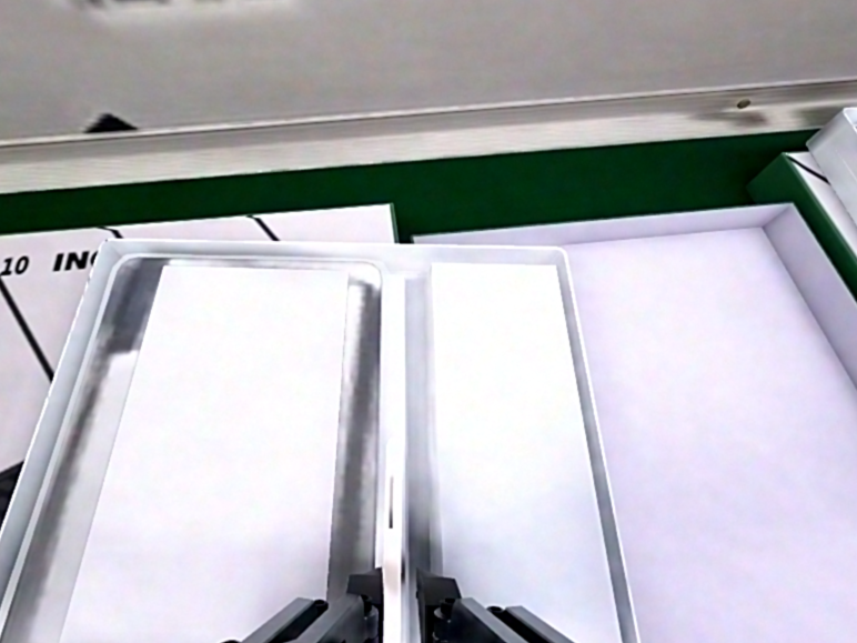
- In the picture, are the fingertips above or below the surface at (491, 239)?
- Below.
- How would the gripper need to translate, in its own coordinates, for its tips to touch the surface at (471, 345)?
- Right by 1.5 inches / up by 3.9 inches / forward by 0.3 inches.
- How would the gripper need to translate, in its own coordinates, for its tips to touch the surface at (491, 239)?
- Right by 2.7 inches / up by 7.2 inches / forward by 2.9 inches.
